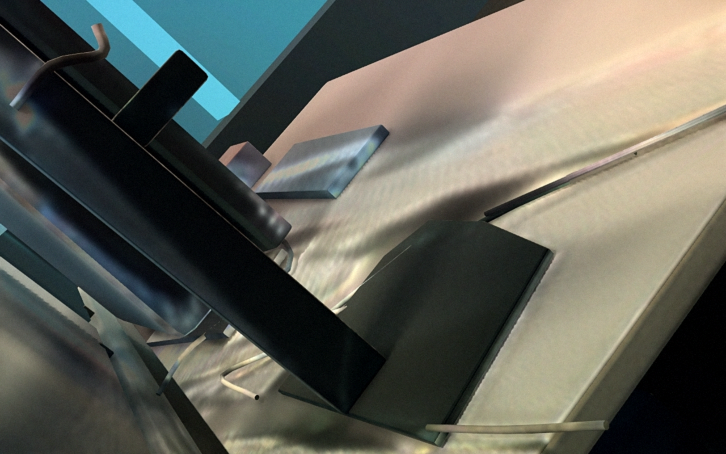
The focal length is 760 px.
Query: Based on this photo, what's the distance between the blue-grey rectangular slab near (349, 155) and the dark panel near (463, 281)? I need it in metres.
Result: Somewhere around 0.567 metres.
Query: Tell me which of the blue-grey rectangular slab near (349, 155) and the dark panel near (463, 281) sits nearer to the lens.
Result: The closer one is the dark panel.
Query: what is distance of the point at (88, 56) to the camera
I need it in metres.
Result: About 0.563 metres.
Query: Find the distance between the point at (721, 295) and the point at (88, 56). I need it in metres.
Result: 0.595 metres or so.
